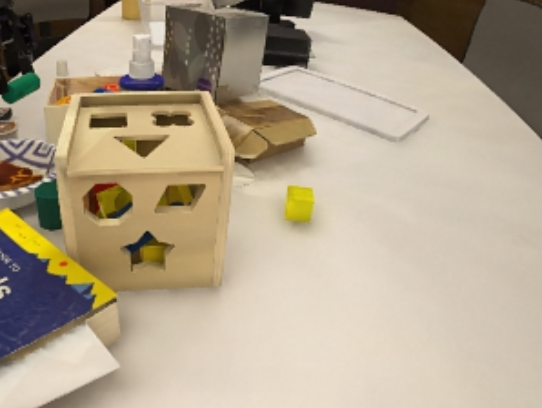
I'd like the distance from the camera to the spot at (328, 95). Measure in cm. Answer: Approximately 94.7 cm.
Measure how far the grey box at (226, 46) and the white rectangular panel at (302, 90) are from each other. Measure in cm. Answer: Approximately 32.5 cm.
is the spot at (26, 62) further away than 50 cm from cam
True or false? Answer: True.
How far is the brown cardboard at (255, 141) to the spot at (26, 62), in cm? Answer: Approximately 37.2 cm.
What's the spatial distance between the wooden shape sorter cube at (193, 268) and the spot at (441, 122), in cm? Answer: Approximately 69.2 cm.
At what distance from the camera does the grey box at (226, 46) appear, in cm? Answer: Approximately 65.2 cm.
